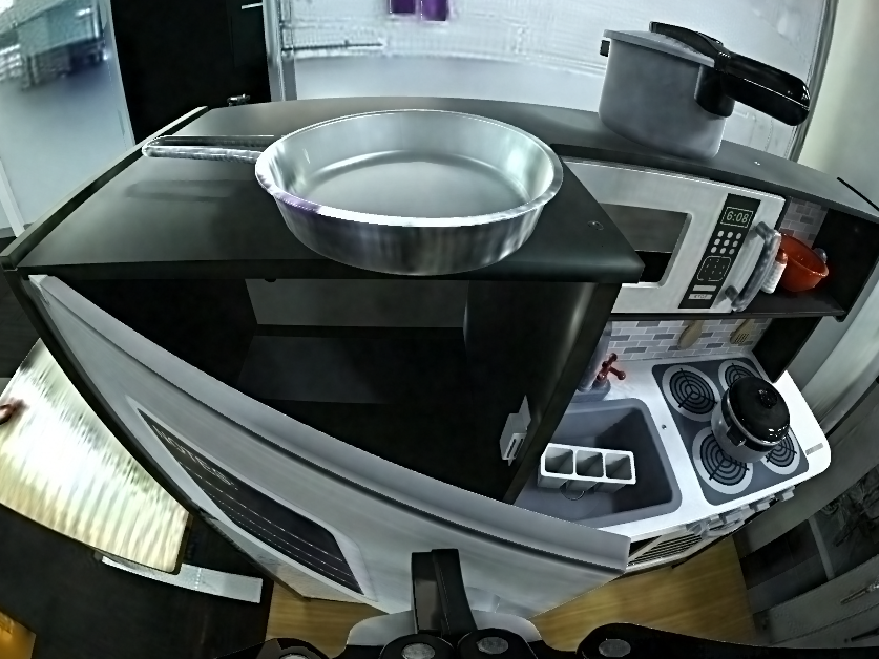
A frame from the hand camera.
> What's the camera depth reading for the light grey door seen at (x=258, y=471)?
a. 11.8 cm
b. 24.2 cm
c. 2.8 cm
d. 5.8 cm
a. 11.8 cm
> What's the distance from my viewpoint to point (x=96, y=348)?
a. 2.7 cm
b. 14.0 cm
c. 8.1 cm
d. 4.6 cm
b. 14.0 cm
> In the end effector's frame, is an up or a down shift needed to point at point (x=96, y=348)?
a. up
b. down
a. up
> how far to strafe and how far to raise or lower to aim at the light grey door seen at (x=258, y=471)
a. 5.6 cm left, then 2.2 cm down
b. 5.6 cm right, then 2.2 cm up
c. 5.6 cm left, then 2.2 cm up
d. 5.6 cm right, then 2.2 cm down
c. 5.6 cm left, then 2.2 cm up
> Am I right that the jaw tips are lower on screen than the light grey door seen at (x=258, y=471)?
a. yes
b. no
a. yes
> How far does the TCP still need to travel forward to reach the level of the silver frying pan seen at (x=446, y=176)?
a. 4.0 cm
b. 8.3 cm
b. 8.3 cm
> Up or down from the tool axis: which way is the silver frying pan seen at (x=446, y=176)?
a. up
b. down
a. up
